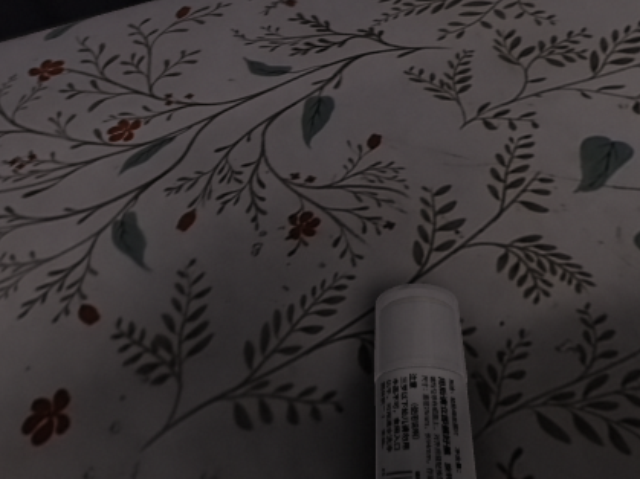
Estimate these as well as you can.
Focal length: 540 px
Report the depth value at the spot at x=556, y=69.
Options: 11.4 cm | 23.9 cm | 50.1 cm

23.9 cm

What is the depth value of the glue stick cap at x=405, y=337?
Options: 26.4 cm | 82.4 cm | 14.9 cm | 46.6 cm

14.9 cm

Give the depth of the spot at x=287, y=170 relative to the camera.
Options: 11.1 cm | 5.5 cm | 22.6 cm

22.6 cm

Please report the distance between the lens and the spot at x=289, y=90.
Options: 6.1 cm | 9.8 cm | 15.8 cm | 25.4 cm

25.4 cm

Depth to the spot at x=248, y=247, please.
Options: 43.0 cm | 9.8 cm | 20.6 cm

20.6 cm

Quick one: the spot at x=38, y=17 nearer the lens than the spot at x=277, y=173?
Options: No | Yes

No

What's the distance from my viewpoint to the spot at x=533, y=331?
Options: 1.7 cm | 3.7 cm | 17.3 cm | 8.0 cm

17.3 cm

